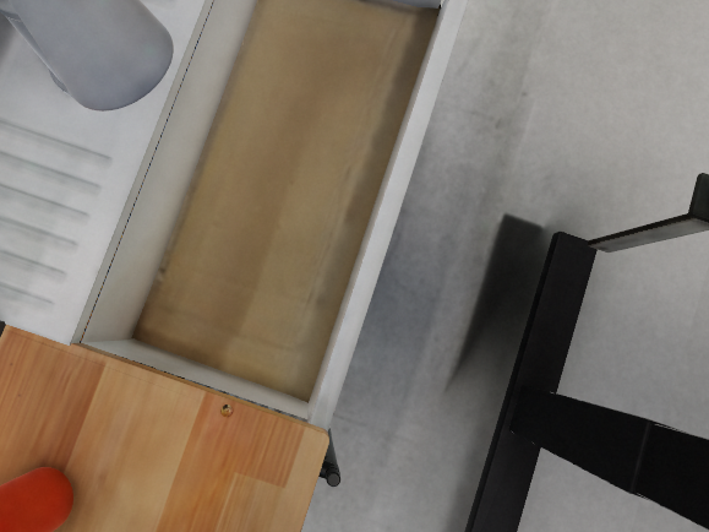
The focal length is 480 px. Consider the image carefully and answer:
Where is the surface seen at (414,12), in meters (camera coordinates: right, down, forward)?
(0.047, -0.203, 0.393)

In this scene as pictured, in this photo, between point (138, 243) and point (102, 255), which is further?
point (138, 243)

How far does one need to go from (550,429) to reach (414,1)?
1.801 feet

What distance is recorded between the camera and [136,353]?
309 mm

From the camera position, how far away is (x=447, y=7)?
0.330 meters

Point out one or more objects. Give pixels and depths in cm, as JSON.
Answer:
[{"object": "tap spout", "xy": [94, 61], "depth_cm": 14.0}, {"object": "red bottle", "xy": [1, 527], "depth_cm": 19.4}]

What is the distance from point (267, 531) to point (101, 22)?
0.840ft

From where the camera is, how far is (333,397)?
0.290 meters

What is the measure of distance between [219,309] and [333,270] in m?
0.092

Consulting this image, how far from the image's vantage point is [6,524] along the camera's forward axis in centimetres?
19.8

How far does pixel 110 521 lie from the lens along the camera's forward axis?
0.849ft

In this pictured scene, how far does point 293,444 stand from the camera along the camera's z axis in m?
0.273

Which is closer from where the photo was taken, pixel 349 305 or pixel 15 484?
pixel 15 484

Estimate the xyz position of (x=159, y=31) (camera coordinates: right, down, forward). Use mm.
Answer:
(-64, -77, 154)

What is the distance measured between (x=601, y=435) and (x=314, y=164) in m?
0.445

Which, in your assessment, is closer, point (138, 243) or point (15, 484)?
point (15, 484)

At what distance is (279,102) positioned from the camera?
38.7cm

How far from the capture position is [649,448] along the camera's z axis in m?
0.486
